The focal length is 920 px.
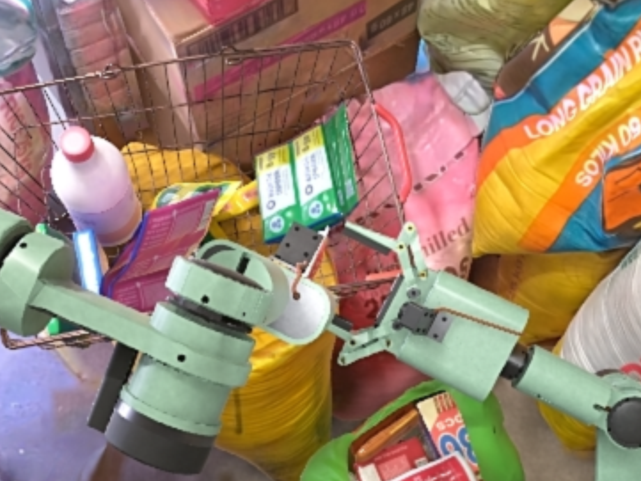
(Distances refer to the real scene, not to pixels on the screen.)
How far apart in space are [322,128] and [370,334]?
43.4 centimetres

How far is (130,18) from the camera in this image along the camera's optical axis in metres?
1.252

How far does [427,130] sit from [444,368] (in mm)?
596

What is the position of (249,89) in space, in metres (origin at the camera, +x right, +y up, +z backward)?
(-0.094, 0.199, -1.224)

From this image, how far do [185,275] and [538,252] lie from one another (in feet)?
2.966

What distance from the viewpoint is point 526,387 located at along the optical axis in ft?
2.834

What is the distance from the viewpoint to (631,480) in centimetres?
91.2

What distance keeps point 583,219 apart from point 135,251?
23.69 inches

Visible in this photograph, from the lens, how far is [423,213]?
1357 mm

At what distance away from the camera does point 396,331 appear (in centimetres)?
86.9

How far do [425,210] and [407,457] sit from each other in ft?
1.191

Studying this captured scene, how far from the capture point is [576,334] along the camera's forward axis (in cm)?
134.0

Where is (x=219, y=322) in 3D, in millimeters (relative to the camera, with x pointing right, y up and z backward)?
(-51, -41, -460)

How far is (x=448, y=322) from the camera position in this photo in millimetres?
859

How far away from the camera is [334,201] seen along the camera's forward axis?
1192mm

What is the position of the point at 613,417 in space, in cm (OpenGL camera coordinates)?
(27.9, -16.9, -86.8)

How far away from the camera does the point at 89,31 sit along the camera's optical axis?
1313 mm
